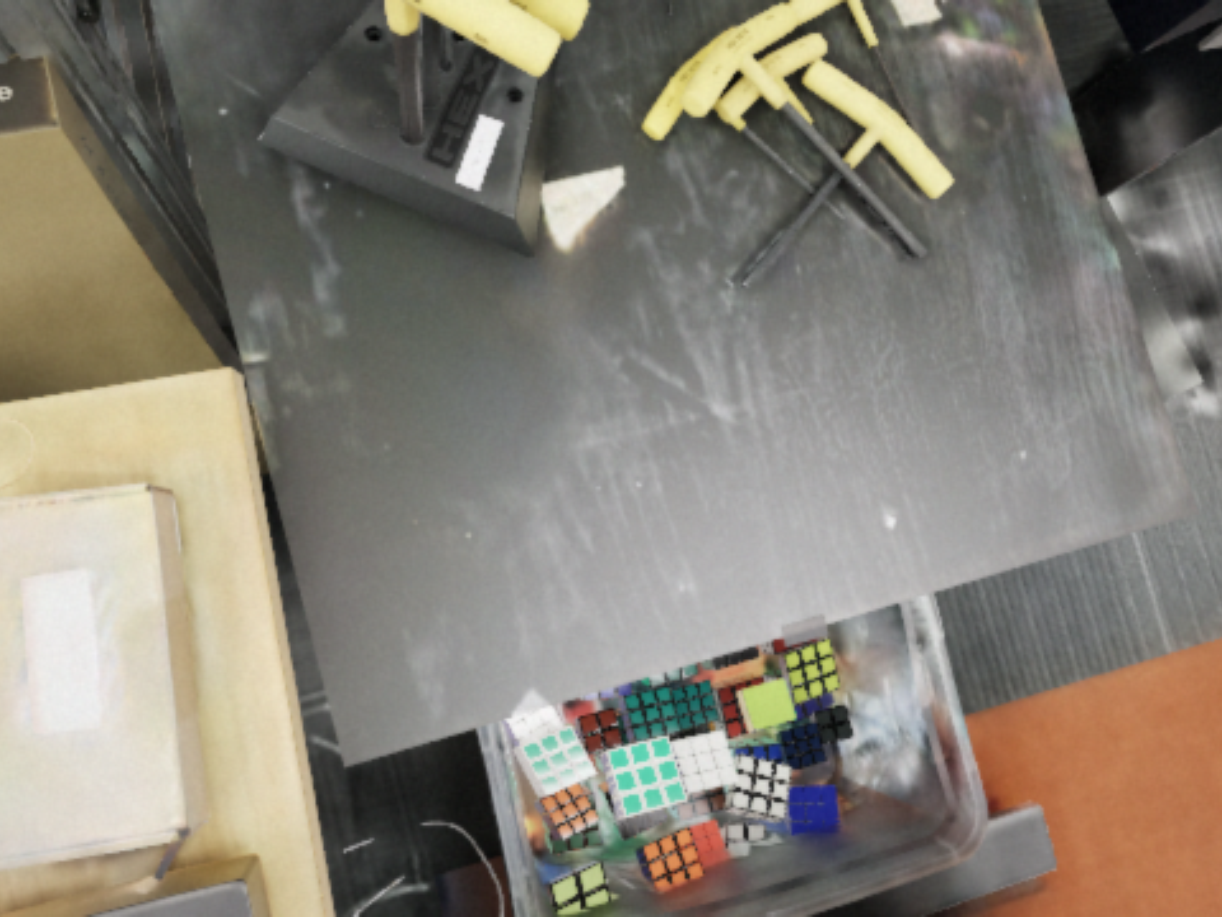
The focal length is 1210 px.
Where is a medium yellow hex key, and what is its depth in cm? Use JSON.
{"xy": [882, 126], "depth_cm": 68.1}
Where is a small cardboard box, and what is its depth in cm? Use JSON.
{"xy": [42, 709], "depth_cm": 52.5}
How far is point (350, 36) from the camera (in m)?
0.615
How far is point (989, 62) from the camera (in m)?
0.712
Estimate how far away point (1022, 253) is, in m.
0.701
